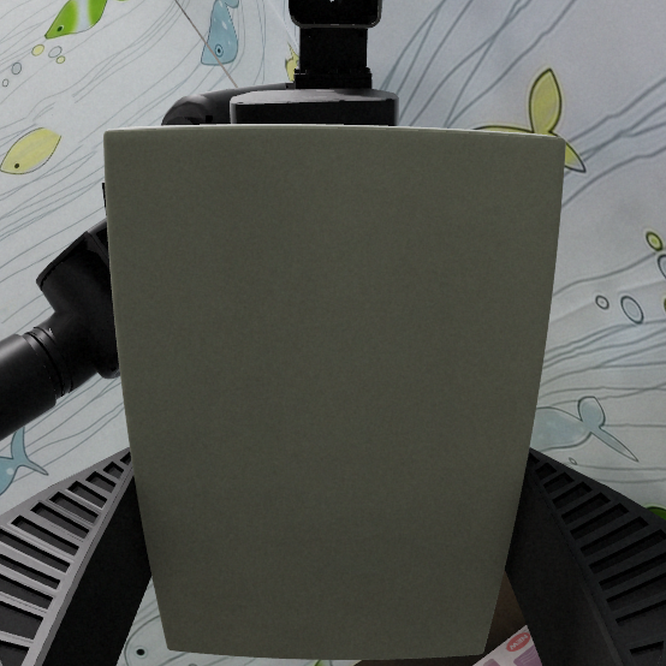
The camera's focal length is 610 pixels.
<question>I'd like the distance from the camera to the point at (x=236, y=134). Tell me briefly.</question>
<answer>It's 91 mm away.</answer>
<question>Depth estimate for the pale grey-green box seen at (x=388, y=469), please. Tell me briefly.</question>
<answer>Looks like 113 mm.</answer>
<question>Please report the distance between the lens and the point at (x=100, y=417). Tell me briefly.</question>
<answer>About 662 mm from the camera.</answer>
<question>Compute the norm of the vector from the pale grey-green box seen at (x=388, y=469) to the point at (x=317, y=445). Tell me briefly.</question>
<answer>About 14 mm.</answer>
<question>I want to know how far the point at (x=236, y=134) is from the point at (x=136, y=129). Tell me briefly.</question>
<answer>I get 17 mm.</answer>
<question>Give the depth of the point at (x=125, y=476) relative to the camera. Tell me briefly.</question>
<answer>It's roughly 114 mm from the lens.</answer>
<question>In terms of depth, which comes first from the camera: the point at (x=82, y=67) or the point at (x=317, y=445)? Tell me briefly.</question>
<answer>The point at (x=317, y=445) is closer to the camera.</answer>
